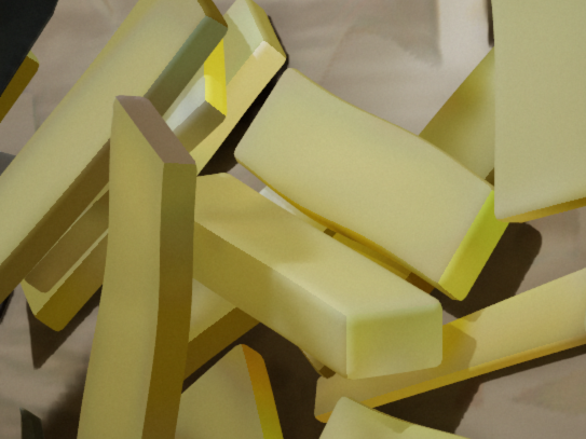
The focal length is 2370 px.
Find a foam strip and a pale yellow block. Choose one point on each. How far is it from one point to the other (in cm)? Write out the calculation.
Foam strip: at (387, 186), depth ≈ 51.6 cm
Pale yellow block: at (287, 280), depth ≈ 49.6 cm
Offset in the image plane ≈ 2.9 cm
Depth offset = 51.6 − 49.6 = 2.0 cm
Straight-line distance = √(offset in the image plane² + depth offset²) = √(2.9² + 2.0²) = 3.5 cm
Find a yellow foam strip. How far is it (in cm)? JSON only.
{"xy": [145, 383], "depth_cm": 53.5}
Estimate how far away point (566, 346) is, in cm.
47.9
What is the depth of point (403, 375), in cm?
50.7
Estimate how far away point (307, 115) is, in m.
0.548
